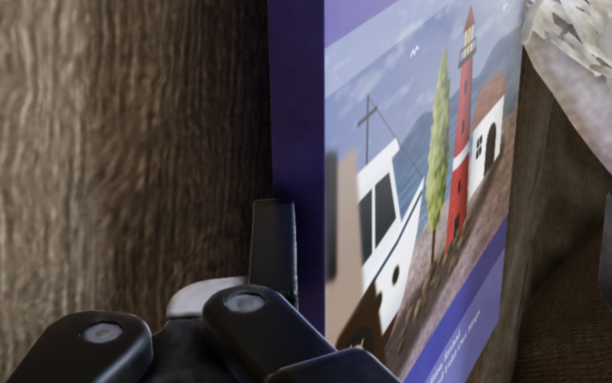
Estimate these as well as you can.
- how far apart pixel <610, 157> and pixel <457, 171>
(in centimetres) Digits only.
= 8.5
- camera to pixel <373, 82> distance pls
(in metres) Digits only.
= 0.173
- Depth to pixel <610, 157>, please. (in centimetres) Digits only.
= 30.4
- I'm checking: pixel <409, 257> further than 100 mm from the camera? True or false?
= True.
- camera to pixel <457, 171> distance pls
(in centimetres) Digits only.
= 24.5
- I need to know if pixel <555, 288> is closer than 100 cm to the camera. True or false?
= True.
